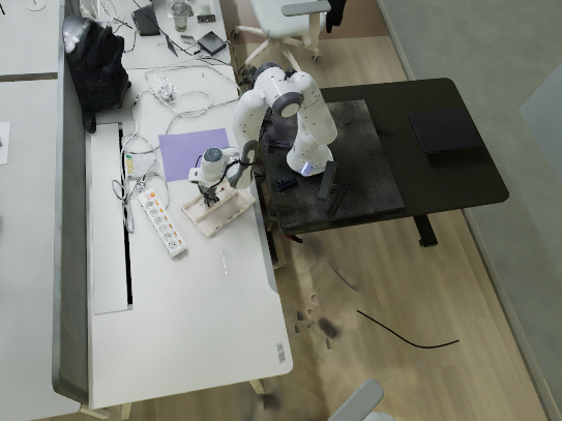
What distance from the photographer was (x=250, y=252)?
2057 mm

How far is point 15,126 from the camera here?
216.8 cm

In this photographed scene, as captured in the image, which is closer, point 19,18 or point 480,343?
point 19,18

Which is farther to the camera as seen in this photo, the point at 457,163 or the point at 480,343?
the point at 480,343

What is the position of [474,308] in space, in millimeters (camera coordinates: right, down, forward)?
(1162, 589, 2884)

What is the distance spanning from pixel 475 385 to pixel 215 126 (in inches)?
78.94

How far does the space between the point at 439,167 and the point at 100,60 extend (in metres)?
1.688

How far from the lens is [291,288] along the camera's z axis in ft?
9.086

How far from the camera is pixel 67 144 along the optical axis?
179.6 centimetres

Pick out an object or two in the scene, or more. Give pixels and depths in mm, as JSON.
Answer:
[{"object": "white power strip", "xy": [166, 236], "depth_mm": 2003}, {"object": "black backpack", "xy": [104, 77], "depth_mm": 1997}]

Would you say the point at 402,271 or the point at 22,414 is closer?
the point at 22,414

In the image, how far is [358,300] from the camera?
9.177 ft

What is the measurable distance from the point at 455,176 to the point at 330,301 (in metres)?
0.992

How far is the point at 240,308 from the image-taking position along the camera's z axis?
1939 mm

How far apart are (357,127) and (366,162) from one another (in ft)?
0.703

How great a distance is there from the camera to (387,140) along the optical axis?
244.1 centimetres

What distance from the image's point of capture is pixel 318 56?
358.8 cm

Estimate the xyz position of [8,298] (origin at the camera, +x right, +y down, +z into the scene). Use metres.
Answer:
(-1.067, 0.344, 1.819)
